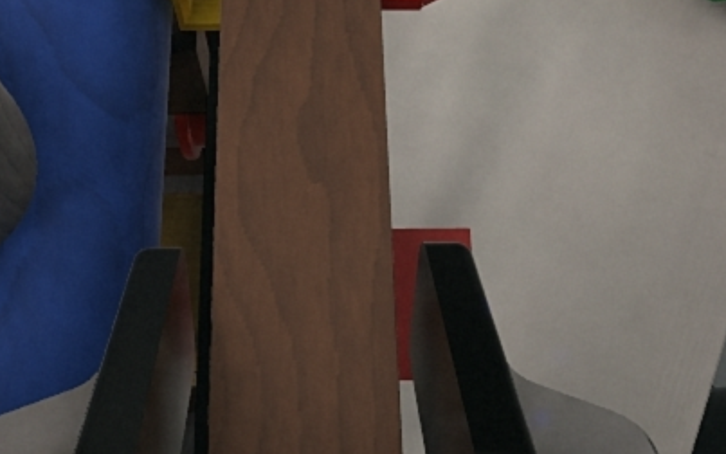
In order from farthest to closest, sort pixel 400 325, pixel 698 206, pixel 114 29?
pixel 698 206 → pixel 400 325 → pixel 114 29

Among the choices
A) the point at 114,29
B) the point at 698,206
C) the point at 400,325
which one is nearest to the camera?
the point at 114,29

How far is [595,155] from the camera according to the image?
0.37 meters

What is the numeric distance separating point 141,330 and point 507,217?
293mm

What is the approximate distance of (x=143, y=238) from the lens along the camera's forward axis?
0.12 metres

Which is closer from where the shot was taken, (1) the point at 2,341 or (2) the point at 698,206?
(1) the point at 2,341

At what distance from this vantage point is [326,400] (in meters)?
0.09

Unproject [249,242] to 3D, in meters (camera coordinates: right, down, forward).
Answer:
(-0.015, 0.002, 0.099)

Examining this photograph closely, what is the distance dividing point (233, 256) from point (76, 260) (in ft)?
0.09

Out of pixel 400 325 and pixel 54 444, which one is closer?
pixel 54 444

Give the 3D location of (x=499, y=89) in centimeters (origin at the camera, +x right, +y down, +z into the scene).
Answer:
(6.8, -6.9, 38.1)

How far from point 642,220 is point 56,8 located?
308mm

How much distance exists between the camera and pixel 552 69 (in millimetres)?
386

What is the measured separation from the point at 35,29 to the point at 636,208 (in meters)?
0.31

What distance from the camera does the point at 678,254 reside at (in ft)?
1.18

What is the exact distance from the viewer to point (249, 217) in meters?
0.10

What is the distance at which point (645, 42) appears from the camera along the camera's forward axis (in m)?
0.40

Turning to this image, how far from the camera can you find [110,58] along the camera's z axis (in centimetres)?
12.2

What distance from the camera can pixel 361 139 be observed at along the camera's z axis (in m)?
0.10

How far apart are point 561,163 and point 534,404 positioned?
30.5 cm

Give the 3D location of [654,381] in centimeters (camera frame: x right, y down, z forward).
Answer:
(12.8, 6.8, 34.0)

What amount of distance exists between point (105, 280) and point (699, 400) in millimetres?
301
